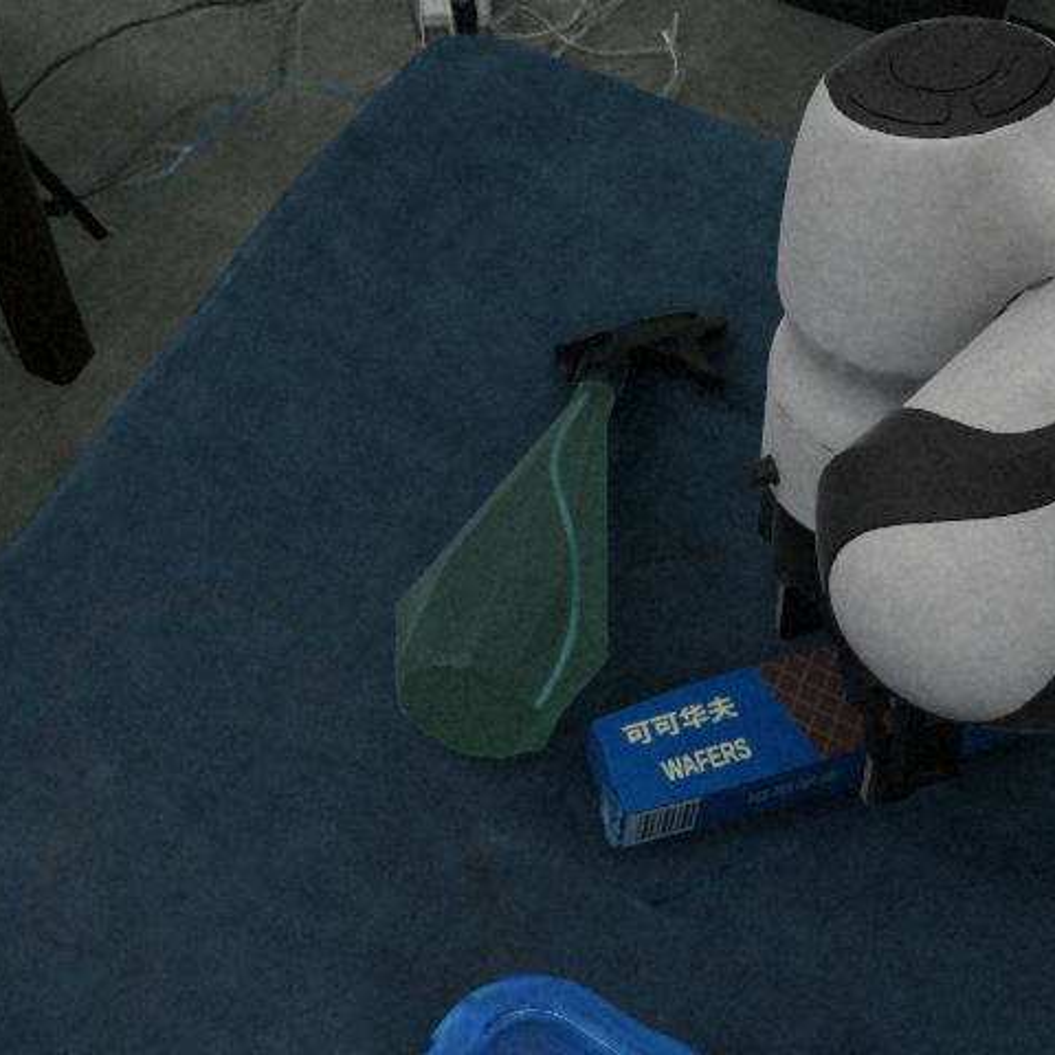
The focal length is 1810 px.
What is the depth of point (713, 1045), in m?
0.740
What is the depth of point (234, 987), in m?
0.745
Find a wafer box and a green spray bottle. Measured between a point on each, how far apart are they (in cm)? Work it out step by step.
Wafer box: at (695, 770), depth ≈ 76.1 cm
Green spray bottle: at (543, 596), depth ≈ 75.7 cm
Difference in the image plane ≈ 9.7 cm
Depth difference = 76.1 - 75.7 = 0.4 cm
Total distance = √(difference in the image plane² + depth difference²) = √(9.7² + 0.4²) = 9.7 cm
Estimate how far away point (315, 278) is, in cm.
95.5
